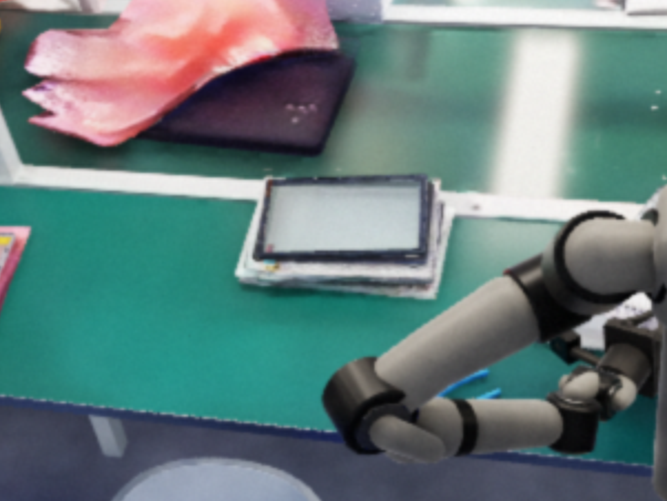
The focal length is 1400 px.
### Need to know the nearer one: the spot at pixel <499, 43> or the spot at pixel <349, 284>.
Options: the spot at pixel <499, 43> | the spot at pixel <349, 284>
the spot at pixel <349, 284>

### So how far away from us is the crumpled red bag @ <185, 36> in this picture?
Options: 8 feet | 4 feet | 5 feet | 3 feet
8 feet

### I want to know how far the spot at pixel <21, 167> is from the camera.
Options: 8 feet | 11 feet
8 feet

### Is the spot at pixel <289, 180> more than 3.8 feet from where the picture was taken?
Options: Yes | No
Yes

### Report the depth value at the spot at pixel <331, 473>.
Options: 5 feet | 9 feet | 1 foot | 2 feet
9 feet

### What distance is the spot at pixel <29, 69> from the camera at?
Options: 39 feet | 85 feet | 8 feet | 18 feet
8 feet

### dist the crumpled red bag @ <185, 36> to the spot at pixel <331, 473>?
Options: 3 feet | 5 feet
3 feet

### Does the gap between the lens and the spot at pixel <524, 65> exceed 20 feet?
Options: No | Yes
No

